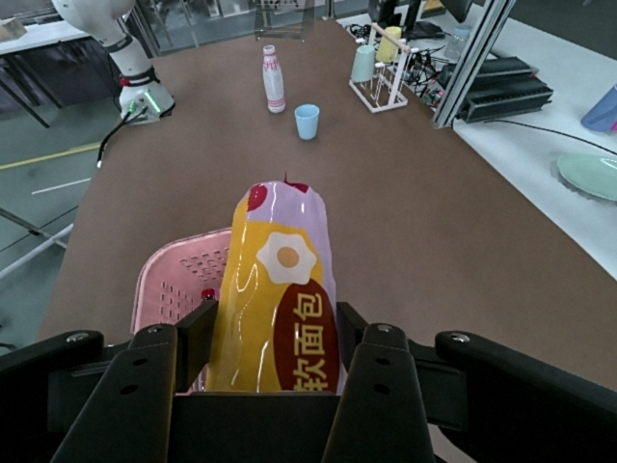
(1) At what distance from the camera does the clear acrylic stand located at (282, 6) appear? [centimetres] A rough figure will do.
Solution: 115 cm.
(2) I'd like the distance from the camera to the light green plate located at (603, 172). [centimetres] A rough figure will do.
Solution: 67 cm.
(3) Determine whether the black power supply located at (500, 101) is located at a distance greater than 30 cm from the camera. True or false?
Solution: True.
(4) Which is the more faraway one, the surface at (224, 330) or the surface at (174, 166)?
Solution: The surface at (174, 166).
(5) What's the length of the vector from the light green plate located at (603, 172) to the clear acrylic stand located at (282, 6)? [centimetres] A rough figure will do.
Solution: 142 cm.
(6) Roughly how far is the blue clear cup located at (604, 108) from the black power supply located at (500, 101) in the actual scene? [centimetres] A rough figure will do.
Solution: 24 cm.
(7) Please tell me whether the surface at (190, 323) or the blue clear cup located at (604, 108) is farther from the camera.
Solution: The blue clear cup located at (604, 108).
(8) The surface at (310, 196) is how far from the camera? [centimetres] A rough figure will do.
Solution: 13 cm.
